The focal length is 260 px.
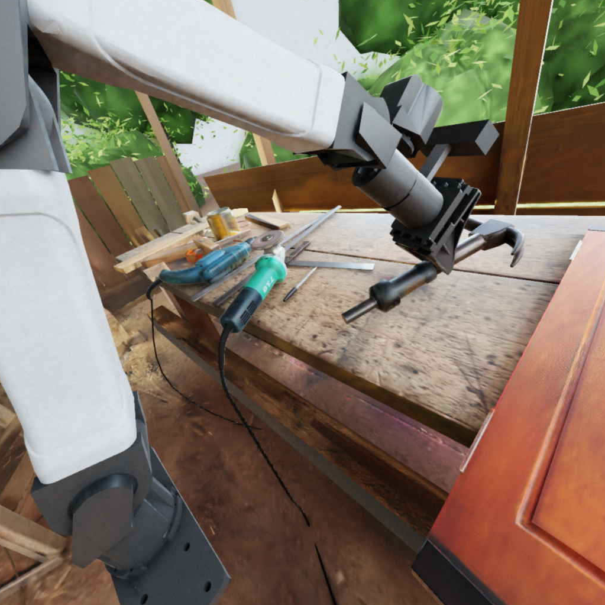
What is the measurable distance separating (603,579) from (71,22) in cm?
45.0

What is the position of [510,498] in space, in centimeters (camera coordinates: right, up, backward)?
(17.6, -16.0, -22.9)

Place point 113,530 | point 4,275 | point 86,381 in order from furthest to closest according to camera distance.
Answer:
point 113,530 → point 86,381 → point 4,275

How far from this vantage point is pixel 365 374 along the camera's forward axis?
388 mm

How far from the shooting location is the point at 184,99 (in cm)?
16.3

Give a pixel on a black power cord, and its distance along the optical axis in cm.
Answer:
[220,353], 51.4 cm

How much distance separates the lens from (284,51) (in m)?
0.169

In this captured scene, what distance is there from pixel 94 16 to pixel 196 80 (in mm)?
49

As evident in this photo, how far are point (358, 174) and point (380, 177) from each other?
2.8 centimetres

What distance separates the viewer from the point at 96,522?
0.212m

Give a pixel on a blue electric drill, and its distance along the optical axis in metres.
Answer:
[230,260], 0.778 metres

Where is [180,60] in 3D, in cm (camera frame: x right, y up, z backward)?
(-7.1, 14.5, -14.3)

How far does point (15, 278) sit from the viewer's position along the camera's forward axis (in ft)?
0.479

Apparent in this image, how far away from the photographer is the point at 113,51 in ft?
0.418

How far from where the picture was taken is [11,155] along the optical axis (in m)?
0.121

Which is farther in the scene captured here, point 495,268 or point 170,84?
point 495,268

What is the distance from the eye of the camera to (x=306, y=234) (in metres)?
0.886

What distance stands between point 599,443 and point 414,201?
11.19 inches

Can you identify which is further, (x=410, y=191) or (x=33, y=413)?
(x=410, y=191)
